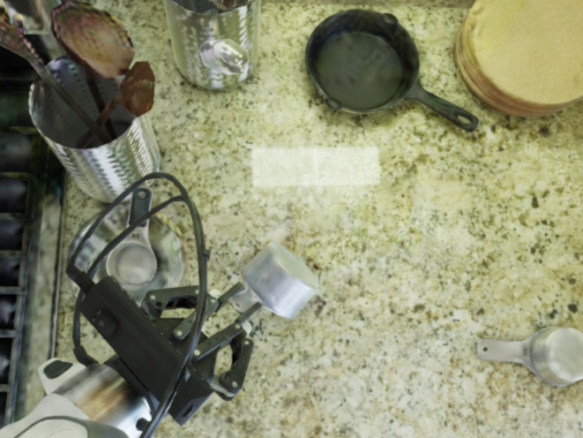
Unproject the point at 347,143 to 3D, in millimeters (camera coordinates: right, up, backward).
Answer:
(76, 101, -918)

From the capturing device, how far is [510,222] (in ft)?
2.960

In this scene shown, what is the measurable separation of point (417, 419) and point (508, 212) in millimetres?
295

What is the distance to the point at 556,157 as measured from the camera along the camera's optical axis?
93.3 centimetres

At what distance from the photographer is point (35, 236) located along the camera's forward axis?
84.8 cm

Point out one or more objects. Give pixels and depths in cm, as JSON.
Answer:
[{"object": "round tan slab", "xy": [471, 79], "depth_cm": 91.7}, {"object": "black frying pan", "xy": [337, 51], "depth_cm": 95.1}, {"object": "whisk", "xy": [227, 3], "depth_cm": 79.3}, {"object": "cast iron stove grates", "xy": [19, 176], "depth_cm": 84.0}, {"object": "reddish-brown utensil", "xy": [139, 82], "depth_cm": 69.6}]

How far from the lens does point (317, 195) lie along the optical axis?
89.5cm

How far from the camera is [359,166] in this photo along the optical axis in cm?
91.0

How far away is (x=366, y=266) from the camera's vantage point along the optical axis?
87.3 centimetres

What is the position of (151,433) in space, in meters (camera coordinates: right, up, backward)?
(-0.094, -0.143, -0.456)

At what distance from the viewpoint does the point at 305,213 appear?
2.910ft

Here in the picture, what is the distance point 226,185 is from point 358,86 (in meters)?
0.229

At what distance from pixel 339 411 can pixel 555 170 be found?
43.5cm

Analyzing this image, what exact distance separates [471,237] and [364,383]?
9.29 inches

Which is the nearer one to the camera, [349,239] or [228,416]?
[228,416]

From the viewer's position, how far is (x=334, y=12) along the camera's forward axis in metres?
0.973

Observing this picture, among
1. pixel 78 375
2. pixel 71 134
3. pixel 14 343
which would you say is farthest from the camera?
pixel 71 134

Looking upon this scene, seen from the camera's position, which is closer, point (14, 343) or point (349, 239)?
point (14, 343)
